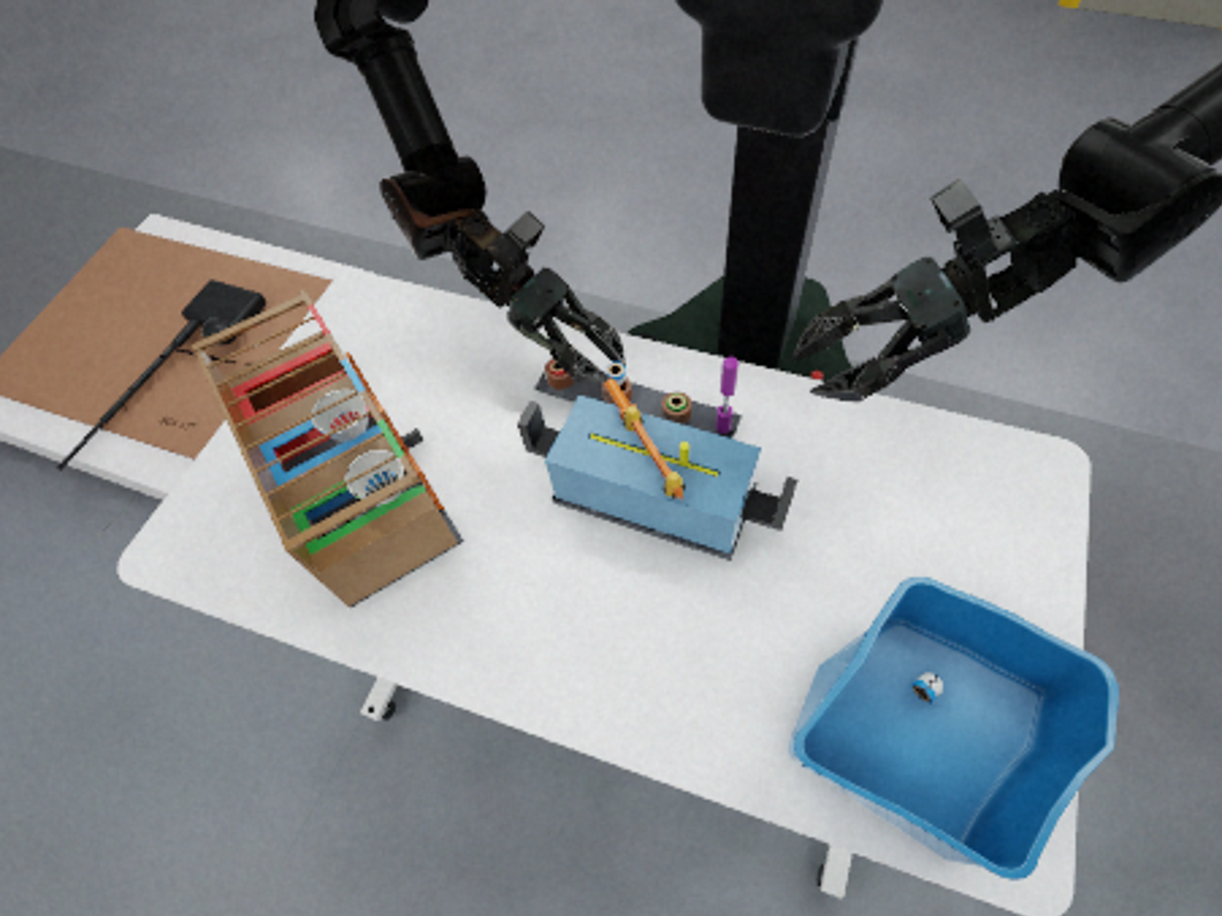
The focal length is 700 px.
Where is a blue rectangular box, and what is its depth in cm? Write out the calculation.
Location: (643, 497)
Edges: (517, 429), (788, 513)
Span in pixels = √((788 - 517)² + (513 - 429)²) = 284 px
Real span ≈ 35.0 cm
Depth = focal length × real span / span in pixels = 700 × 35.0 / 284 = 86.3 cm
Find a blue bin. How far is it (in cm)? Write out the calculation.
Location: (1028, 746)
Edges: (890, 823), (1022, 618)
Span in pixels = √((1022 - 890)² + (823 - 618)²) = 244 px
Real span ≈ 25.8 cm
Depth = focal length × real span / span in pixels = 700 × 25.8 / 244 = 74.0 cm
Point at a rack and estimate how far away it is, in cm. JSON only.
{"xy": [345, 537], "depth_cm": 81.2}
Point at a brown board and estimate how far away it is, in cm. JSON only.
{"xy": [277, 291], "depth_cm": 212.1}
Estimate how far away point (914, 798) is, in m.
0.743
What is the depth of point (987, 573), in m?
0.871
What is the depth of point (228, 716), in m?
1.604
